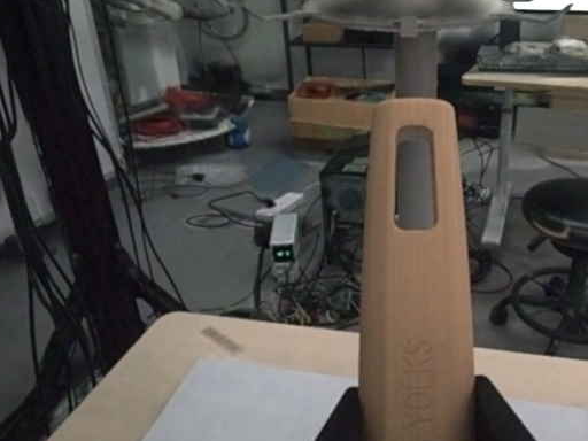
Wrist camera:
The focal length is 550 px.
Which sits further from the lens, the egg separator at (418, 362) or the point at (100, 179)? point at (100, 179)
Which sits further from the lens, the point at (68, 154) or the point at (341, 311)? point at (341, 311)
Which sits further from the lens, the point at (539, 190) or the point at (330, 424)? point at (539, 190)
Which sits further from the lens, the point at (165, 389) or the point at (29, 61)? point at (29, 61)
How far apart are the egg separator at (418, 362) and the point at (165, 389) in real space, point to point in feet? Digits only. 2
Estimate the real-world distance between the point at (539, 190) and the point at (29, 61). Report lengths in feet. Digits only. 4
